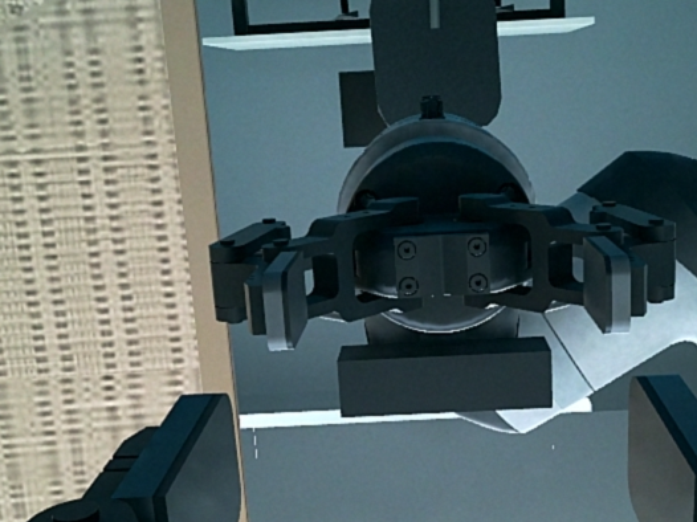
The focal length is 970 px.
Along the line the hand is pointing, how far ahead of the fingertips does pixel (464,198) lie (inches)? Number only.
7.7

Please estimate how far pixel (382,183) lies ahead of the gripper tips along its pointing axis. (in inches) Number only.
8.9

Shift the hand to face pixel (464,198): how much over and up or down (inches)?
0.5 right; 0.2 up

Pixel (382,183) sideways from the fingers: how far (inches)?
0.7 left

is it lined up with pixel (648,231) within 2 inches or not
True or false?
False.

